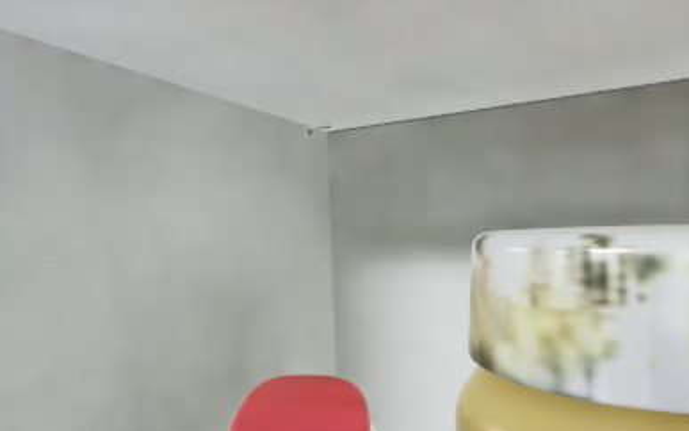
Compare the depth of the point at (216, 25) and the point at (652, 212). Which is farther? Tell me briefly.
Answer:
My answer is the point at (652, 212).
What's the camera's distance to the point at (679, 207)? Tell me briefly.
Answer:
About 8.7 inches from the camera.
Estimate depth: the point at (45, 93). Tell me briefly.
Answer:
Depth: 4.9 inches.
